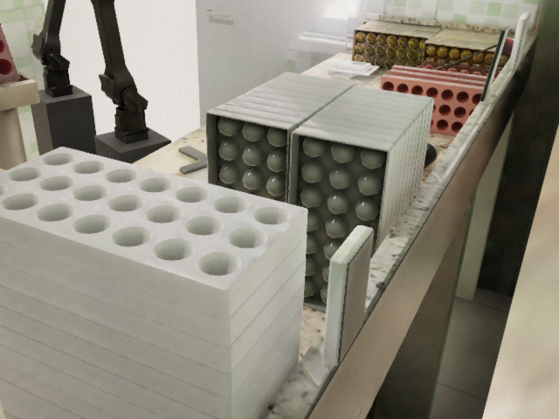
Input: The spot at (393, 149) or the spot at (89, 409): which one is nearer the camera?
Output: That's the spot at (89, 409).
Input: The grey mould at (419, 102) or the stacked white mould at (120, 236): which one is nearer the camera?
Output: That's the stacked white mould.
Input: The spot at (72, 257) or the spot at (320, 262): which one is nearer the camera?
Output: That's the spot at (72, 257).
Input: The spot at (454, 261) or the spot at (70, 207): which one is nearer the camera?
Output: That's the spot at (70, 207).
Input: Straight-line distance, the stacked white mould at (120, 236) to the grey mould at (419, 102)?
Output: Estimated: 0.587 m.
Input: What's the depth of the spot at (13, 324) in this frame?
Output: Looks like 0.526 m.
